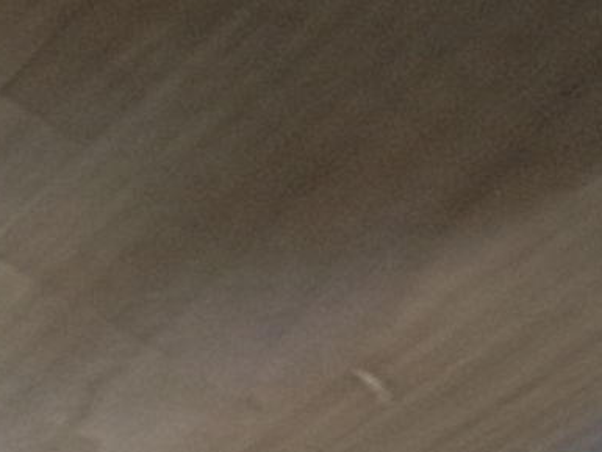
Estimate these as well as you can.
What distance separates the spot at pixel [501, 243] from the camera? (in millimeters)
about 183 mm
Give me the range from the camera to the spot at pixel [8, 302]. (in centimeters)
about 18.1 cm
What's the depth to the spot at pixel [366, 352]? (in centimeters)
about 19.7 cm
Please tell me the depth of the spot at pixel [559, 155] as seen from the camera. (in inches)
about 6.8 in
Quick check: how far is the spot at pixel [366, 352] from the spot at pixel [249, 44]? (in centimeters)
about 6.4 cm
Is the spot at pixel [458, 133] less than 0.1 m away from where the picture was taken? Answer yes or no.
no
